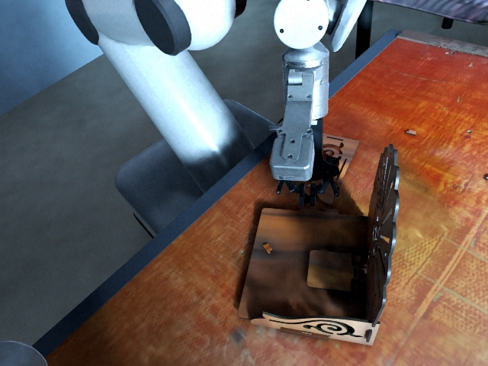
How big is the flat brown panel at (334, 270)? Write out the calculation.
Actual size ≈ 6.8 cm
Opposite edges: (308, 268), (358, 273)
Size in the image = √((358 − 308)² + (273 − 268)²) = 50 px
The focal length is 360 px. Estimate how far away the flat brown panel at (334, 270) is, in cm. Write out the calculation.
Depth = focal length × actual size / size in the image = 360 × 6.8 / 50 = 49.0 cm
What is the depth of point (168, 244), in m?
0.602
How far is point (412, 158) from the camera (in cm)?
62.3
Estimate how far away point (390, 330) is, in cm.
45.6
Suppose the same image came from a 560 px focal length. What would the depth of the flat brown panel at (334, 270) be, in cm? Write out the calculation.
Depth = focal length × actual size / size in the image = 560 × 6.8 / 50 = 76.2 cm
